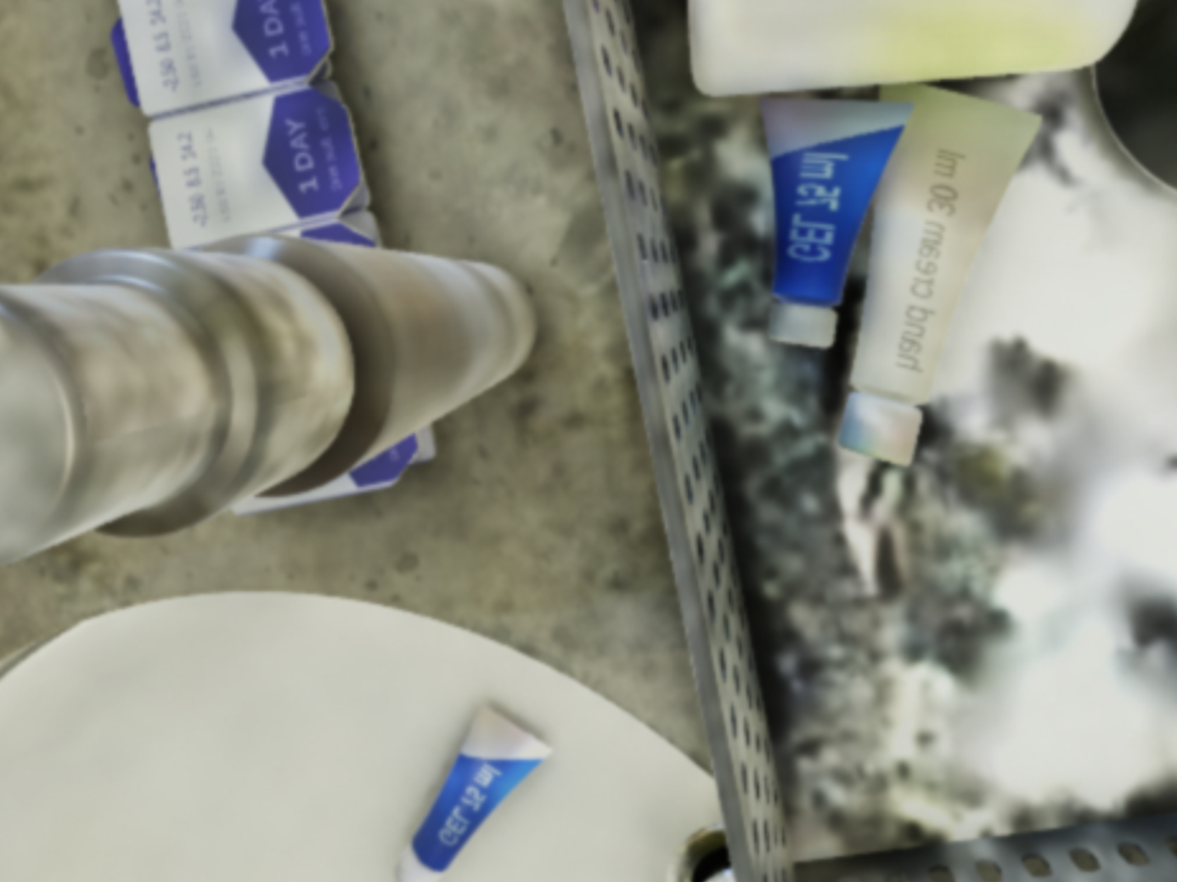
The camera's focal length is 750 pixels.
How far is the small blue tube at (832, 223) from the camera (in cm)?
15.8
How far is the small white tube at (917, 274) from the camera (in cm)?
15.7
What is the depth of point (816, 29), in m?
0.14
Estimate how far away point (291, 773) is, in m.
0.32
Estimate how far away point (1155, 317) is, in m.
0.16
